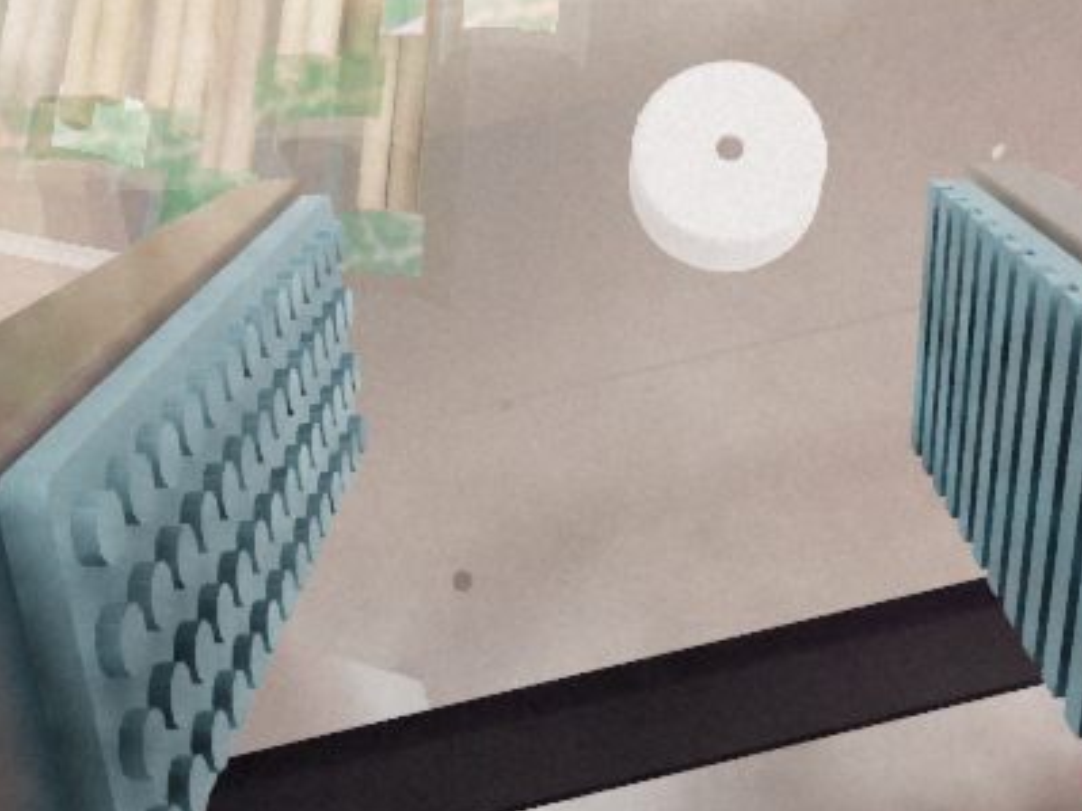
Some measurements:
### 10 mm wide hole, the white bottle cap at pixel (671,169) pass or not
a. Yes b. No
b

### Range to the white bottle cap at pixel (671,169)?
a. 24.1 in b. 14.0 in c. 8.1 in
c

